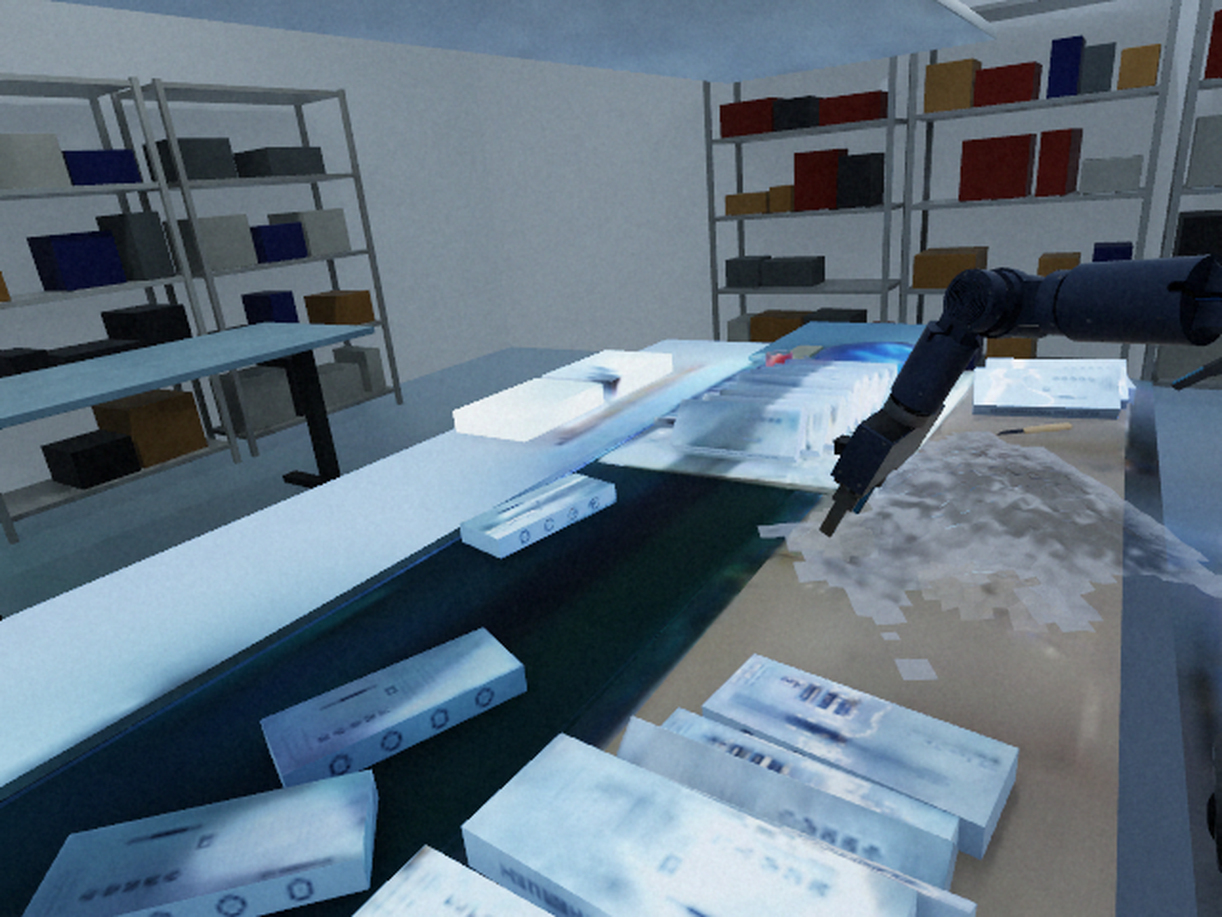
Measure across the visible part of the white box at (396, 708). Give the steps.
True span ≈ 22.1 cm
Edge pixels: (273, 760), (516, 659)
Span in pixels = √((516 − 273)² + (760 − 659)²) = 263 px
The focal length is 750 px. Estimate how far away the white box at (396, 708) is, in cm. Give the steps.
Distance = focal length × true span ÷ span in pixels = 750 × 22.1 ÷ 263 = 63.0 cm
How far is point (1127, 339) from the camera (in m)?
0.650
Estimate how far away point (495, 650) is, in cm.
74.1
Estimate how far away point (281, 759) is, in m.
0.619
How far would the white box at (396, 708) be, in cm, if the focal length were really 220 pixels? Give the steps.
Distance = focal length × true span ÷ span in pixels = 220 × 22.1 ÷ 263 = 18.5 cm
